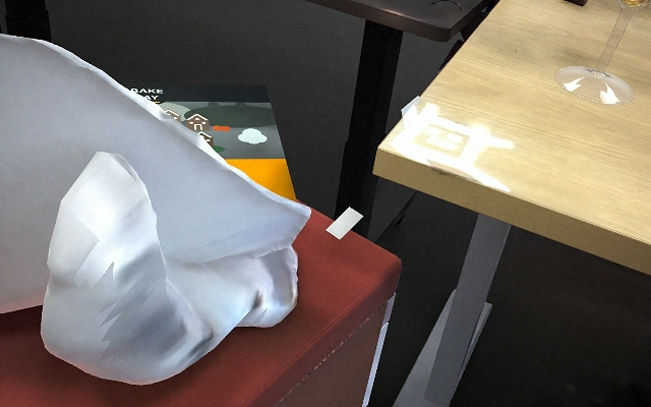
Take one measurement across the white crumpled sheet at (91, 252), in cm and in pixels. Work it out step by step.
True span ≈ 15.1 cm
Edge pixels: (40, 328), (179, 123)
Apparent span = √((179 - 40)² + (328 - 123)²) = 248 px
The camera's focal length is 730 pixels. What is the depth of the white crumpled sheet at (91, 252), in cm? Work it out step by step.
Depth = focal length · true span / apparent span = 730 · 15.1 / 248 = 44.4 cm
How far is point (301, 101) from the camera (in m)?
2.169
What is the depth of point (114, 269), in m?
0.422
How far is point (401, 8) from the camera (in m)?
0.875
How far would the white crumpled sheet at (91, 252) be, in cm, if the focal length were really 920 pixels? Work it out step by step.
Depth = focal length · true span / apparent span = 920 · 15.1 / 248 = 56.0 cm
